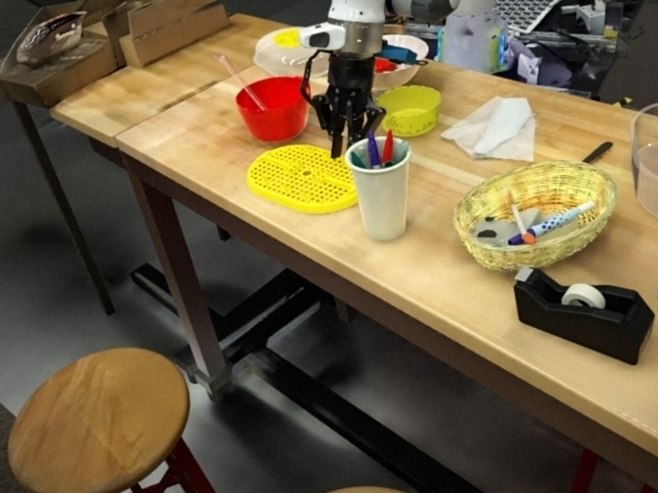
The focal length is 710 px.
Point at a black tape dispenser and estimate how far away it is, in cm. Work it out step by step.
Location: (596, 306)
Opposite edges: (569, 341), (591, 284)
Size in pixels = √((591 - 569)² + (341 - 284)²) = 61 px
Actual size ≈ 7.3 cm
Depth = focal length × actual size / size in pixels = 710 × 7.3 / 61 = 85.0 cm
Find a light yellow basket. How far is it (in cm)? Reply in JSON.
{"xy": [551, 248], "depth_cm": 89.1}
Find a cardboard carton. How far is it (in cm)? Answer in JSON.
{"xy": [135, 36], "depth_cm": 166.4}
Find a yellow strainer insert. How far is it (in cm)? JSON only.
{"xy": [284, 198], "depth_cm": 114.2}
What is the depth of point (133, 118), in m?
1.499
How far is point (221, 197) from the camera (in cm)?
120.6
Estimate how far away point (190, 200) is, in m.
1.449
